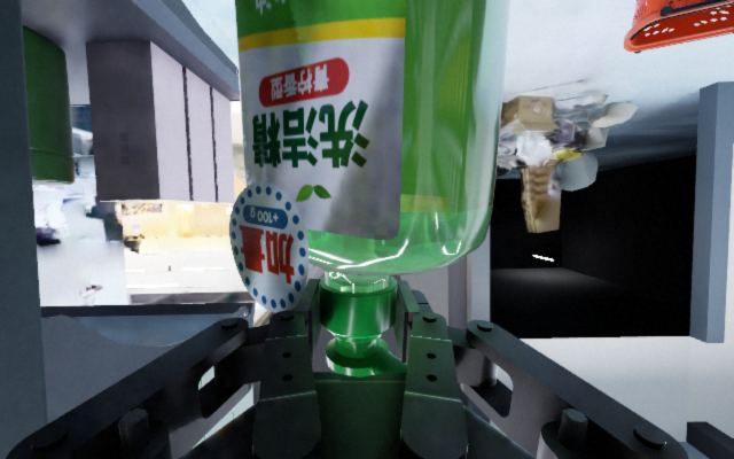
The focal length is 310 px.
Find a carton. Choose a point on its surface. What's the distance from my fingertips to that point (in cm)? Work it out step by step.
Where the fingertips would meet: at (357, 303), depth ~ 15.3 cm
Carton: at (122, 72), depth ~ 28.7 cm
Ahead = object depth - fingertip depth = 28.7 - 15.3 = 13.4 cm
Right of the fingertips ~ -22.0 cm
Down from the fingertips ~ -17.9 cm
Straight-line distance = sqrt(ahead**2 + right**2 + down**2) = sqrt(13.4**2 + (-22.0)**2 + (-17.9)**2) = 31.4 cm
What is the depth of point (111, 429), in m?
0.066
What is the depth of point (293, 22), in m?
0.101
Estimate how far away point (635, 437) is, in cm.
6.6
